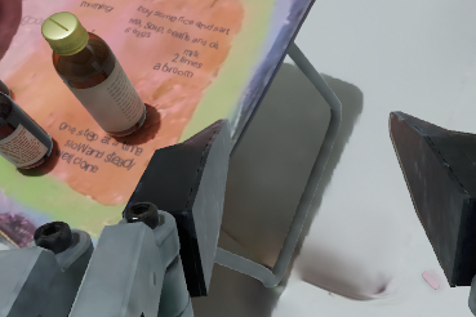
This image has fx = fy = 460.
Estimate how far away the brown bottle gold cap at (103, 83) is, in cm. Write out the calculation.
Actual size ≈ 4.8 cm
Edge pixels: (78, 101), (125, 70)
Size in the image = √((125 - 78)² + (101 - 70)²) = 56 px
Depth = focal length × actual size / size in the image = 460 × 4.8 / 56 = 39.4 cm
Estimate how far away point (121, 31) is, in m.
0.527
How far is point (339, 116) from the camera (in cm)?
74.6
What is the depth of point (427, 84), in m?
0.802
